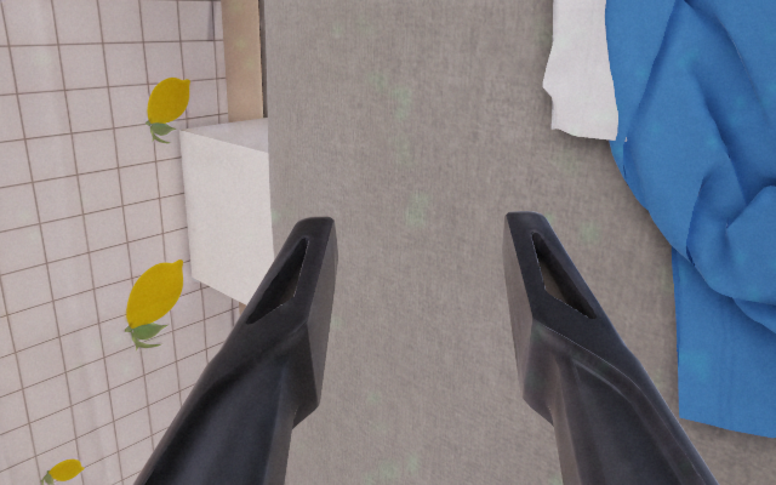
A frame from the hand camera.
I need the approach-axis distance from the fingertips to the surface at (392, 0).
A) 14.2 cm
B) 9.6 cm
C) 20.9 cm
C)

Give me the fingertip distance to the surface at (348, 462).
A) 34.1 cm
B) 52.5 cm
A)

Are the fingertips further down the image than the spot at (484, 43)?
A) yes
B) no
A)

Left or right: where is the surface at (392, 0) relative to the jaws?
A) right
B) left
B)

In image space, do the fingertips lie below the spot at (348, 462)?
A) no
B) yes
A)

